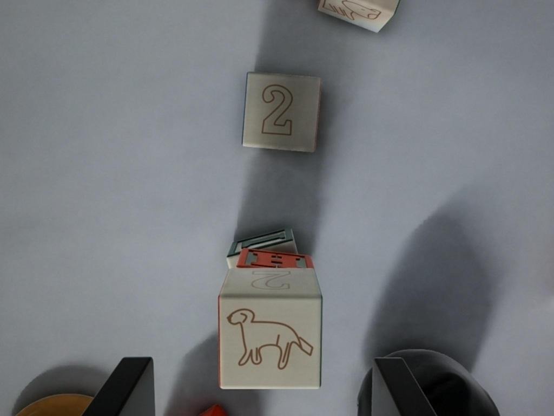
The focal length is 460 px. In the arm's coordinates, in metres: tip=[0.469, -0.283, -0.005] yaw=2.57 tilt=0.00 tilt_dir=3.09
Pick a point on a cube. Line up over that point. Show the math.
Cube: pixel (283, 125)
Where the gripper would land: (265, 355)
Offset right in the picture ≈ 0.006 m
Offset up in the picture ≈ 0.070 m
Picture right, in the arm's axes = (cos(yaw), sin(yaw)) = (cos(2.57), sin(2.57)) = (-0.841, 0.541)
Picture up, in the arm's axes = (-sin(yaw), cos(yaw)) = (-0.541, -0.841)
Move = offset right · picture right + offset up · picture up = 0.006 · (-0.841, 0.541) + 0.070 · (-0.541, -0.841) = (-0.043, -0.056) m
Goal = tip + move = (0.469, -0.283) + (-0.043, -0.056) = (0.426, -0.339) m
Length of the move = √((-0.043)² + (-0.056)²) = 0.071 m
Already lined up (within 0.02 m)? 0.071 ≥ 0.02, so no
